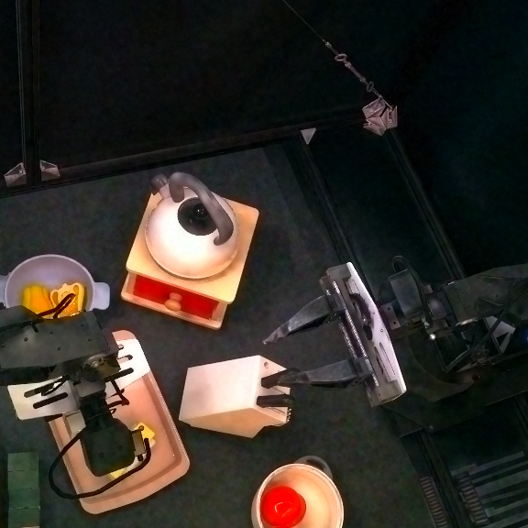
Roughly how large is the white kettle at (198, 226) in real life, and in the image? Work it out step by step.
Real size ≈ 12.2 cm
Edge pixels: (145, 226), (239, 226)
Apparent size = 239 - 145 = 94 px
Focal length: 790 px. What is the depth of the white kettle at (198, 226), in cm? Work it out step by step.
Depth = focal length · real size / apparent size = 790 · 12.2 / 94 = 102.5 cm
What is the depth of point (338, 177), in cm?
130.2
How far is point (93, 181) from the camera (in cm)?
119.8
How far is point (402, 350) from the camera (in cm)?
108.5
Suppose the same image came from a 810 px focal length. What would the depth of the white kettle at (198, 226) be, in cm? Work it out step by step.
Depth = focal length · real size / apparent size = 810 · 12.2 / 94 = 105.1 cm
